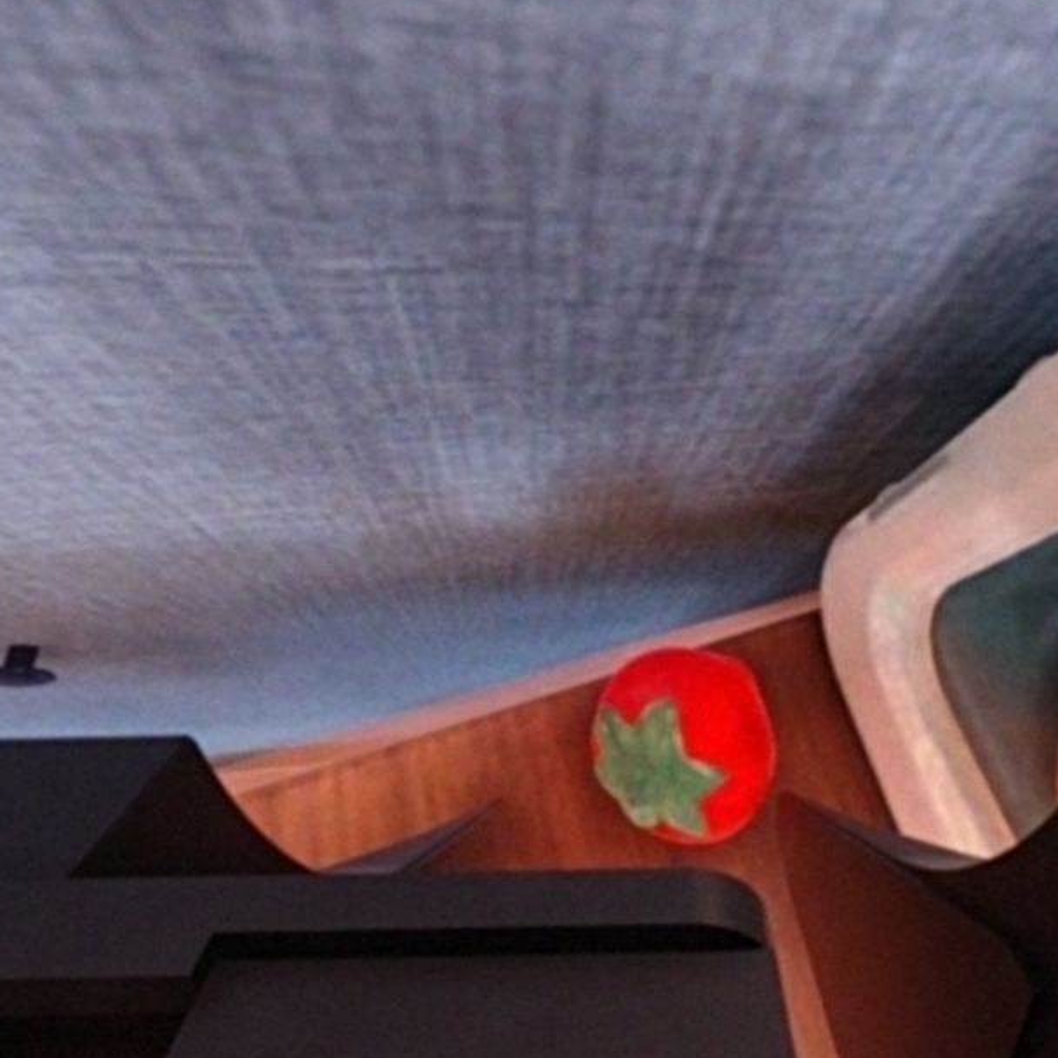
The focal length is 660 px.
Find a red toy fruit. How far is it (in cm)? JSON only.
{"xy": [665, 747], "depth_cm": 13.3}
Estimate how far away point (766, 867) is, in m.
0.159
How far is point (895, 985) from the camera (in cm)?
8.6
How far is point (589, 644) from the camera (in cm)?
39.6
